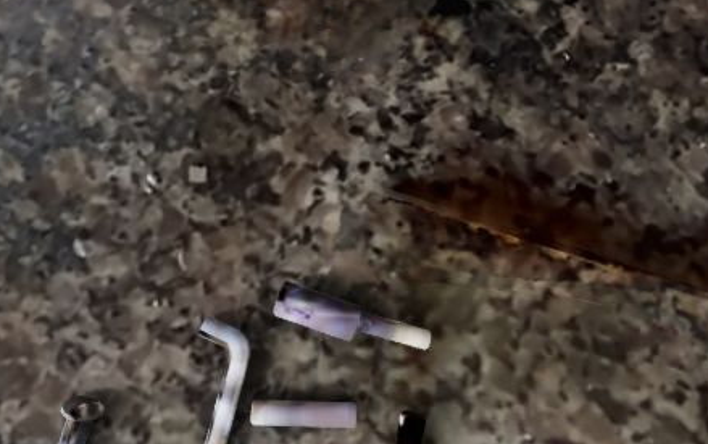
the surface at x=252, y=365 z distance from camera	11.6 cm
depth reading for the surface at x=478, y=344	12.4 cm
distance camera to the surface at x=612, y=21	13.3 cm
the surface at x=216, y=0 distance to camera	11.9 cm
